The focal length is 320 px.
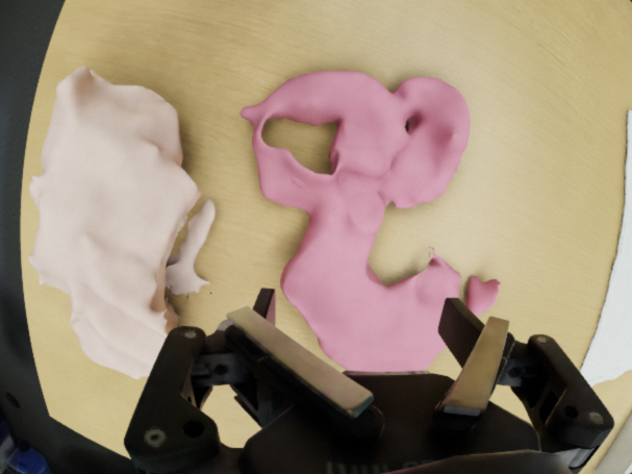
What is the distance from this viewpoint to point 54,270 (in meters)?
0.17

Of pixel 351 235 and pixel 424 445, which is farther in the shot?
pixel 351 235

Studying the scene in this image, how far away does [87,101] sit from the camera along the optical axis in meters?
0.16

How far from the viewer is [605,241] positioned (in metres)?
0.28

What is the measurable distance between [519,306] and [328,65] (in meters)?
0.31

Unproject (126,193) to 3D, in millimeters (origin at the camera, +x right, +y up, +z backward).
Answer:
(-126, 29, -184)

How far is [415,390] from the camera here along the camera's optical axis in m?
0.09

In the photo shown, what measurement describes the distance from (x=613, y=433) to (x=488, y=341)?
0.85 meters

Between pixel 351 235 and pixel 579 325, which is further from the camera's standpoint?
pixel 579 325

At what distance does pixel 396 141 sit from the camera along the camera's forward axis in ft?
0.77

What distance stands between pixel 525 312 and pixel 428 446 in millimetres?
317

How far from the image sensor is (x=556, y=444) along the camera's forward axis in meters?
0.06

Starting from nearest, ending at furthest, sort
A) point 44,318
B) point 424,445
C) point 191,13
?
point 424,445, point 191,13, point 44,318

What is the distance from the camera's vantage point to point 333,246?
249 millimetres

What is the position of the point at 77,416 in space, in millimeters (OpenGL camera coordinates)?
(-378, -287, -349)

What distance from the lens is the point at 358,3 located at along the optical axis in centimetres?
21.9

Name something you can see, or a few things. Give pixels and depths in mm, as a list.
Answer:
- light pink cloth (120, 251): 182 mm

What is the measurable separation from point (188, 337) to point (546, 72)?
36.5cm
